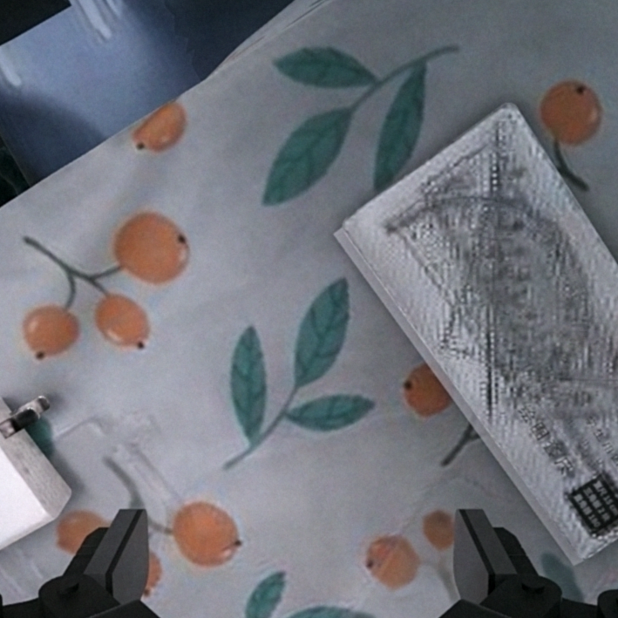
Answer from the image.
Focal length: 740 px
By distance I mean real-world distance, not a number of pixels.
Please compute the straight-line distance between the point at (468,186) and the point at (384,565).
About 16.0 cm.

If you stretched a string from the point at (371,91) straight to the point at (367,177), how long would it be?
About 3.1 cm.

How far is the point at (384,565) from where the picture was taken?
About 31.3 cm.

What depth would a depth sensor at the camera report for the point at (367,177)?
About 27.7 cm.

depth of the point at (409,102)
About 27.1 cm.

